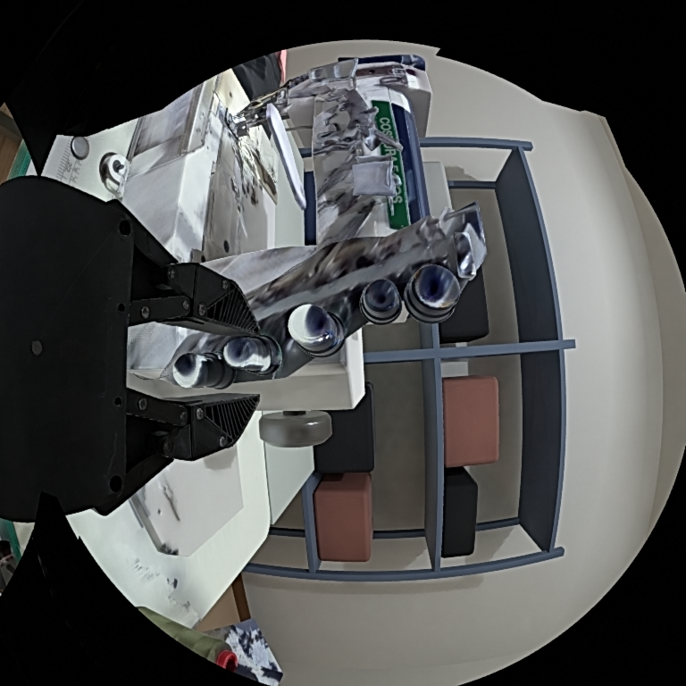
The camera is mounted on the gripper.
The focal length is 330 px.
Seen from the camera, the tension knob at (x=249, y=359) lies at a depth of 0.18 m.
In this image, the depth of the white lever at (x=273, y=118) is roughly 0.18 m.
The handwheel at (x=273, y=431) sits 0.35 m from the camera.
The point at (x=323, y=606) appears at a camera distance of 1.49 m.
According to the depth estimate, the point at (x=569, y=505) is 1.37 m from the camera.
